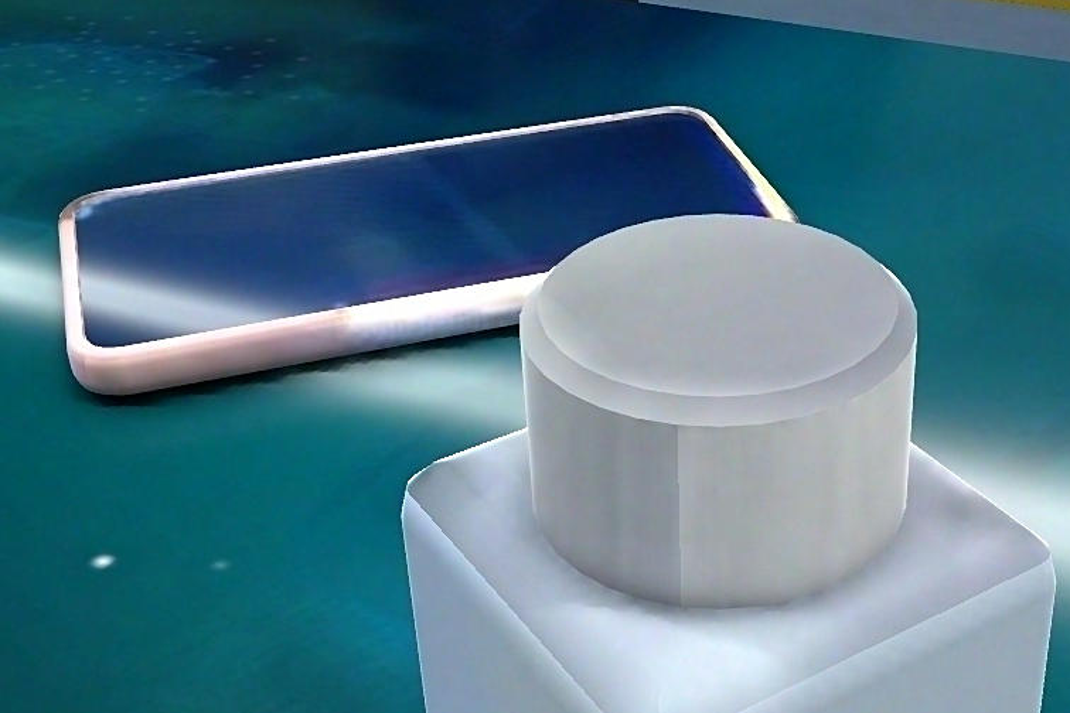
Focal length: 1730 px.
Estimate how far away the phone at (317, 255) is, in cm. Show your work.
Physical size: about 15.9 cm
Opposite edges: (63, 302), (762, 175)
Apparent size = sqrt((762 - 63)^2 + (302 - 175)^2) = 710 px
Distance = focal length * physical size / apparent size = 1730 * 15.9 / 710 = 38.7 cm
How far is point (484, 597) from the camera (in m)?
0.182
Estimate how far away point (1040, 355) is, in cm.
36.5
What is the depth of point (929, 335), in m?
0.372
